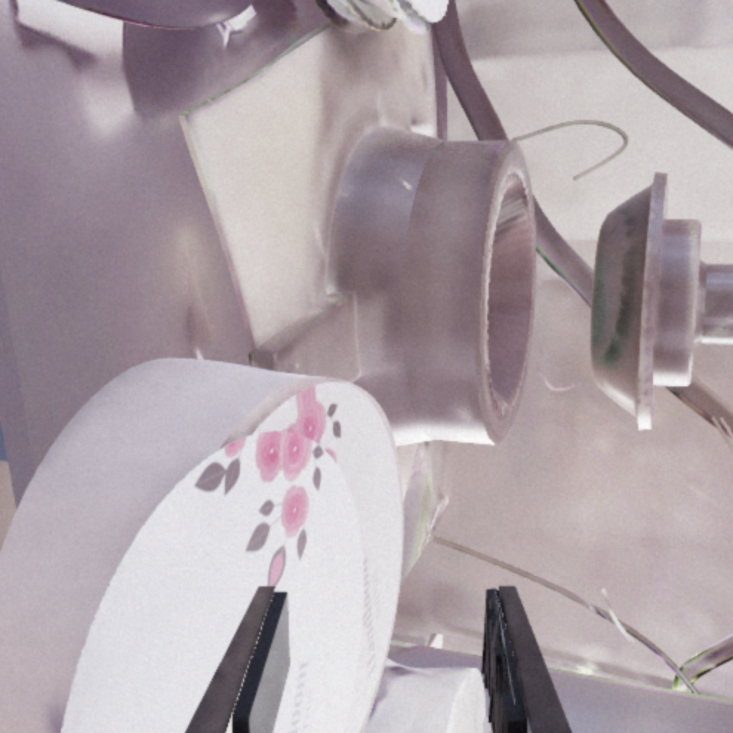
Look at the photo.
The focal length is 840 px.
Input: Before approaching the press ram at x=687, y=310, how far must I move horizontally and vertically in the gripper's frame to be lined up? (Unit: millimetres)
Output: 164 mm to the right; 32 mm up
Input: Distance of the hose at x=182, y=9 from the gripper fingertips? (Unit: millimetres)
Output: ~231 mm
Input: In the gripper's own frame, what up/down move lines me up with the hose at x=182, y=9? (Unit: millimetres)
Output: 162 mm up
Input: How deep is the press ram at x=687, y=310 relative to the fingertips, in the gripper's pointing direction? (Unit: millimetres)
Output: ~299 mm
